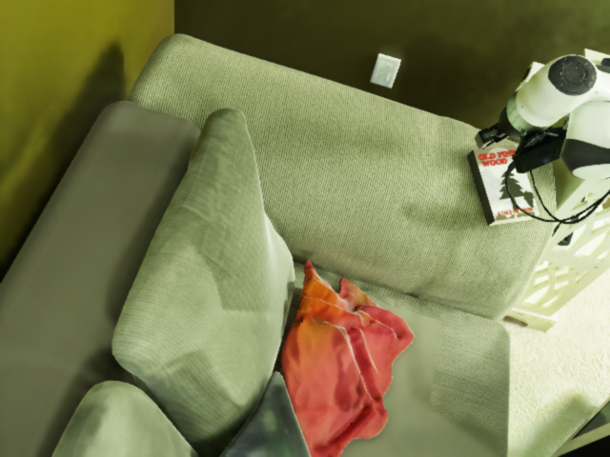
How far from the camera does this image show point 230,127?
1.087 m

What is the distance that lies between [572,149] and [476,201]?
360 mm

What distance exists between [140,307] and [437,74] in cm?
132.5

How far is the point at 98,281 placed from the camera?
1.074 metres

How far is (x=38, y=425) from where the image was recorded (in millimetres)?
937

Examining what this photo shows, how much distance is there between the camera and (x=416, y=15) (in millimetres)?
1732

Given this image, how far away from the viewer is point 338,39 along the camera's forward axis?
1858 mm

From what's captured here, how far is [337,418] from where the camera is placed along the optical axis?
1.282 m

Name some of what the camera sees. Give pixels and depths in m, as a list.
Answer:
- red cloth (317,360): 1.240 m

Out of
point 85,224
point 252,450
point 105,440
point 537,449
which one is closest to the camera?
point 105,440

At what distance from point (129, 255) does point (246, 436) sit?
0.378 m

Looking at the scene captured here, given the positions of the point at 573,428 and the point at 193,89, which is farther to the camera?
the point at 573,428

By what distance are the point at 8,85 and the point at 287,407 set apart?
0.752 m

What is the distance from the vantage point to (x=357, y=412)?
4.358 ft

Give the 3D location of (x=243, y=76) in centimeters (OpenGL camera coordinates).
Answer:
(-13.7, 33.9, -138.3)

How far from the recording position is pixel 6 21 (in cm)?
101.1

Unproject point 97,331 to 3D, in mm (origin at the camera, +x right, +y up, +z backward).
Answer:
(-345, -172, -1032)

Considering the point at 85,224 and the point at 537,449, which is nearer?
the point at 85,224
